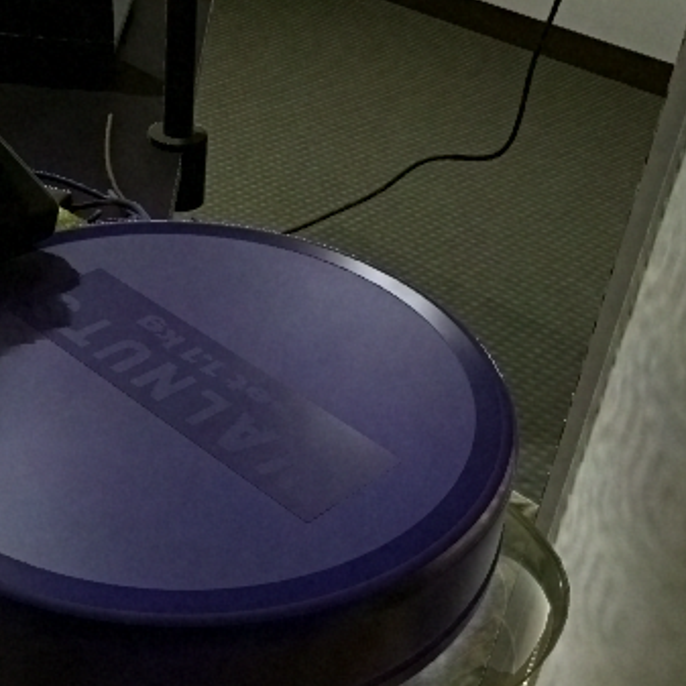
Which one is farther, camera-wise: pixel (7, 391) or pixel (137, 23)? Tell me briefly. Pixel (137, 23), I'd say.
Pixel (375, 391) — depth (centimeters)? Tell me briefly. About 19 cm from the camera.
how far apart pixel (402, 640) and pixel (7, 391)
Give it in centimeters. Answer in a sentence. It comes to 7 cm.
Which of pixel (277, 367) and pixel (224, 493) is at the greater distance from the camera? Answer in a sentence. Pixel (277, 367) is further.
